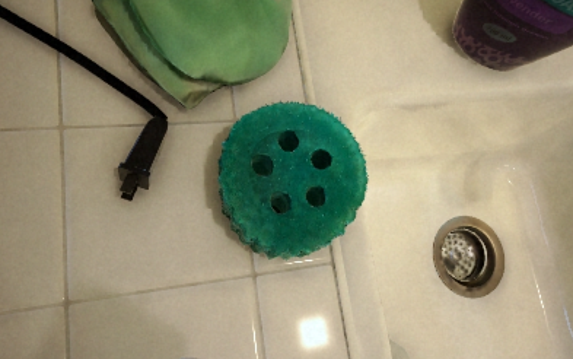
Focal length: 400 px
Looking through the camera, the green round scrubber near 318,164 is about 27.5cm away.
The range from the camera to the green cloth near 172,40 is 26.9cm.
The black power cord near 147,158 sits 25.1cm from the camera.
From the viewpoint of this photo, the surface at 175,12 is 27.7cm away.
